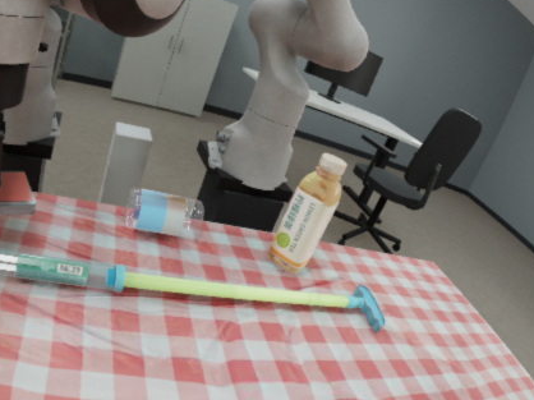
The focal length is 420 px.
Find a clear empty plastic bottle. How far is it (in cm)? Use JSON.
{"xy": [179, 219], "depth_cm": 59.4}
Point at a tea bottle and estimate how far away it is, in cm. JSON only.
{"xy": [297, 230], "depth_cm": 61.7}
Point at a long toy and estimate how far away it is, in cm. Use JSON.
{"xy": [59, 271], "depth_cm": 43.9}
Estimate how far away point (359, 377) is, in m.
0.489
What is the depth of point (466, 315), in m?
0.739
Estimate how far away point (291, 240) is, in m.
0.626
